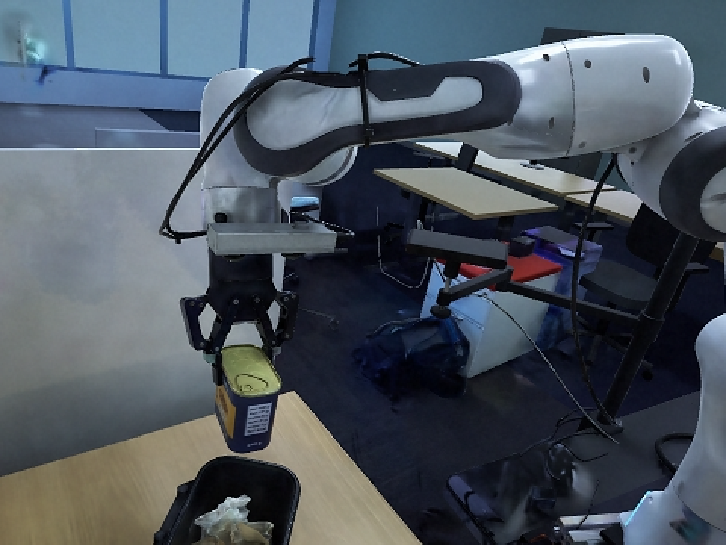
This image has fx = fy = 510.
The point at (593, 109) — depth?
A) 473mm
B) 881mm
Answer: A
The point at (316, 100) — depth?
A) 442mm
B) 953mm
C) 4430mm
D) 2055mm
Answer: A
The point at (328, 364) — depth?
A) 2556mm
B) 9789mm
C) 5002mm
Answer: A
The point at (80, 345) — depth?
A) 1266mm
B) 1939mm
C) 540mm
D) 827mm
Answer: D
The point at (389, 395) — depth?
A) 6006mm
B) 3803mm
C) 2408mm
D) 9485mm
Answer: C
